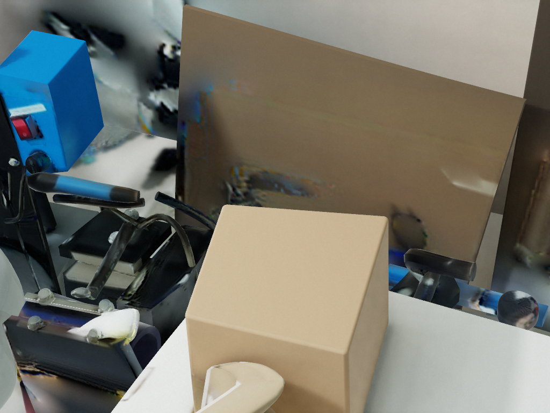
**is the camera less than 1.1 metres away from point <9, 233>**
no

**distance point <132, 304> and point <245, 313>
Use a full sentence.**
As the crow flies, point <132, 304> to point <245, 313> is 0.57 metres.

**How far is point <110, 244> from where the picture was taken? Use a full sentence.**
From where the picture was taken, point <110, 244> is about 2.02 metres away.

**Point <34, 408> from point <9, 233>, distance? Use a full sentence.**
Point <34, 408> and point <9, 233> are 0.22 metres apart.

